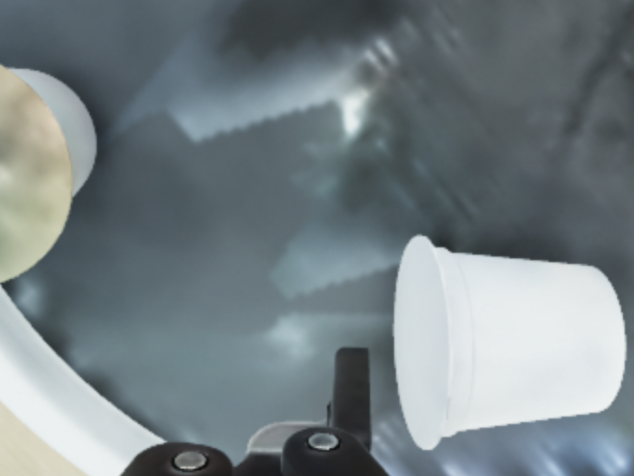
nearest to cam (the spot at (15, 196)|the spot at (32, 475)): the spot at (15, 196)
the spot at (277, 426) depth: 136 mm
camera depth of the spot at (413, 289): 206 mm
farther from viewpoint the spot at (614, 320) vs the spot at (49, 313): the spot at (49, 313)
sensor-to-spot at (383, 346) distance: 230 mm
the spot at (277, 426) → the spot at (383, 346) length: 97 mm
